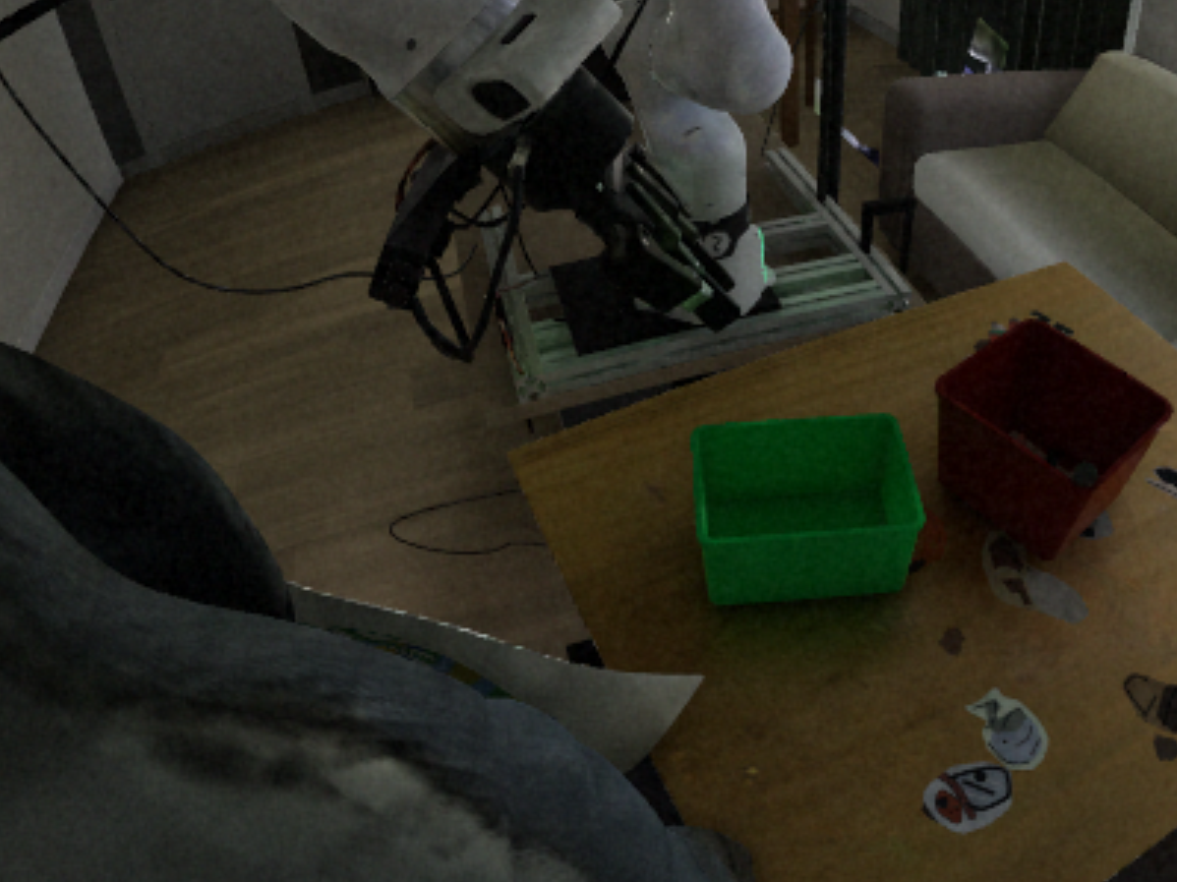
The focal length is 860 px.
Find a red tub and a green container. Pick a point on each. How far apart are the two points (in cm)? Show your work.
Red tub: at (1016, 370), depth ≈ 63.4 cm
Green container: at (827, 473), depth ≈ 61.9 cm
Offset in the image plane ≈ 17.5 cm
Depth offset = 63.4 - 61.9 = 1.5 cm
Straight-line distance = √(offset in the image plane² + depth offset²) = √(17.5² + 1.5²) = 17.6 cm
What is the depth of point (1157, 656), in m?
0.529
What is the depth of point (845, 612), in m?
0.570
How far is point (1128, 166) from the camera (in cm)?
191.3
